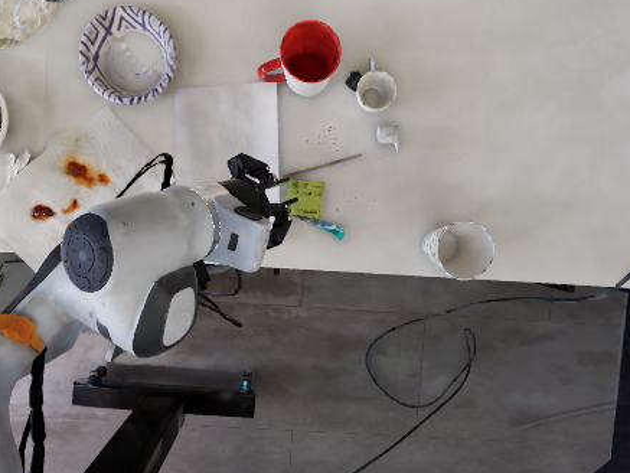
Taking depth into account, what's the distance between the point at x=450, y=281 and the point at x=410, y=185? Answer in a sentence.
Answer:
As the crow flies, the point at x=450, y=281 to the point at x=410, y=185 is 0.99m.
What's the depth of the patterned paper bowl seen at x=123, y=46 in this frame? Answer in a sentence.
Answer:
The depth of the patterned paper bowl seen at x=123, y=46 is 0.75m.
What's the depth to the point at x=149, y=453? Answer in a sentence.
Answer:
The point at x=149, y=453 sits 1.14m from the camera.
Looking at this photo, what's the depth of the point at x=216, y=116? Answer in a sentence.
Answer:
The z-distance from the camera to the point at x=216, y=116 is 0.77m.
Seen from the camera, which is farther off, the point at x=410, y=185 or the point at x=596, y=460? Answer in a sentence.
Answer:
As for the point at x=410, y=185 and the point at x=596, y=460, the farther away is the point at x=596, y=460.
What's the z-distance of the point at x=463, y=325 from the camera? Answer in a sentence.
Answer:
Looking through the camera, the point at x=463, y=325 is about 1.71m away.
